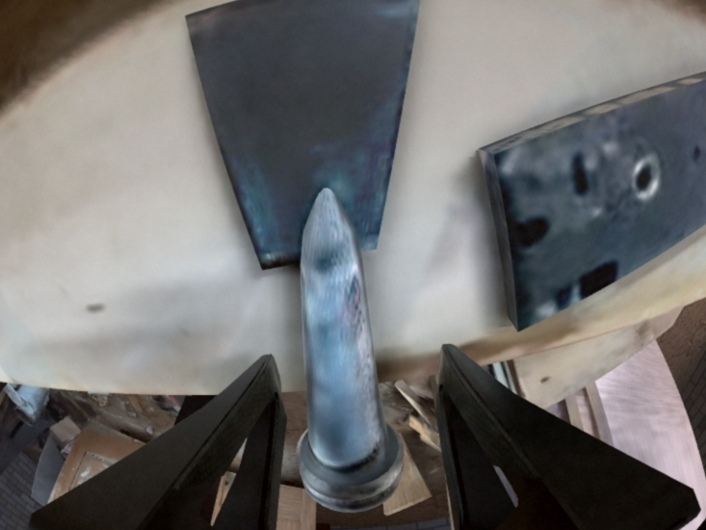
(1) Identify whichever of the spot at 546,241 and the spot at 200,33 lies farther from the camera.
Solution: spot at 546,241
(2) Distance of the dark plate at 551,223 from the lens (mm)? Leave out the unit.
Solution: 87
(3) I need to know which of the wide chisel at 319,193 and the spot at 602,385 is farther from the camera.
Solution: spot at 602,385
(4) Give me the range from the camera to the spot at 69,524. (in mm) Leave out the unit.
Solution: 24
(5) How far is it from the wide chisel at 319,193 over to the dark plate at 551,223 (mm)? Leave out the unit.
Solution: 68
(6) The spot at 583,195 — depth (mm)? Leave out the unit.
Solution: 83
